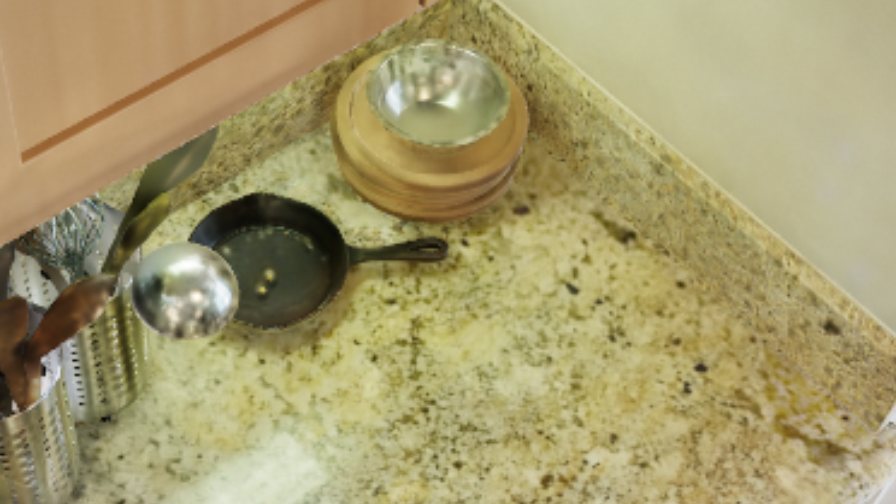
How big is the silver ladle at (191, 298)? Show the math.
Physical size ≈ 8.5 cm
Endpoints: (147, 254), (221, 329)
Size in pixels = √((221 - 147)² + (329 - 254)²) = 105 px
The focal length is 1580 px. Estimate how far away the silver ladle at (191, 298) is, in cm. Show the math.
Depth = focal length · physical size / size in pixels = 1580 · 8.5 / 105 = 127.9 cm
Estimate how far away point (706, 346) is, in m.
1.521
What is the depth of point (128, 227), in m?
1.308
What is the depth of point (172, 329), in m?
1.251
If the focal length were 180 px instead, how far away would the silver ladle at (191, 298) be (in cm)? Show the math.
Depth = focal length · physical size / size in pixels = 180 · 8.5 / 105 = 14.6 cm
